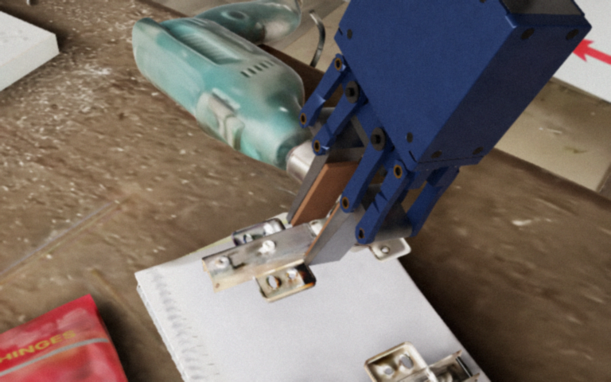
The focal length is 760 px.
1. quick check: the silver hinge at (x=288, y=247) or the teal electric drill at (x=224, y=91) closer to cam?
the silver hinge
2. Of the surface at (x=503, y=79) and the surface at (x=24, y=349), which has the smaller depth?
the surface at (x=503, y=79)
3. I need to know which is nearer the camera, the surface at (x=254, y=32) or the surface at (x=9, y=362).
the surface at (x=9, y=362)
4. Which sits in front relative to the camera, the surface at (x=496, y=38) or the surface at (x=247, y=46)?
the surface at (x=496, y=38)
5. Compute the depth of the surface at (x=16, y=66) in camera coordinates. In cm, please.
roughly 64.6 centimetres
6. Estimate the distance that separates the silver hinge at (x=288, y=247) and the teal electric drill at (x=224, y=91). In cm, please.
roughly 19.1 centimetres
